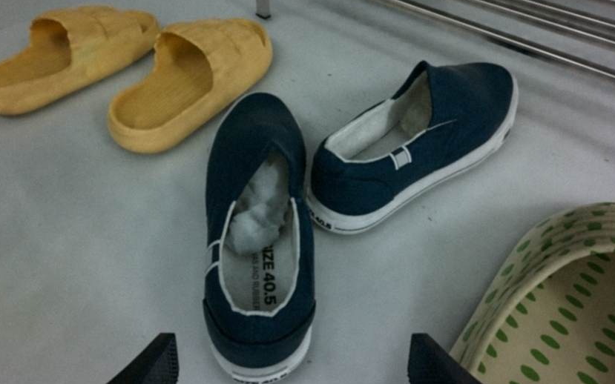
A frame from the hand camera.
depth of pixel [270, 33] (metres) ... 0.53
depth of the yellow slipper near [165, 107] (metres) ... 0.38
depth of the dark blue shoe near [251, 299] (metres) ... 0.24
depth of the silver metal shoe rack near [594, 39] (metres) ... 0.38
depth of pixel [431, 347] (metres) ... 0.14
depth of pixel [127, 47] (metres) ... 0.45
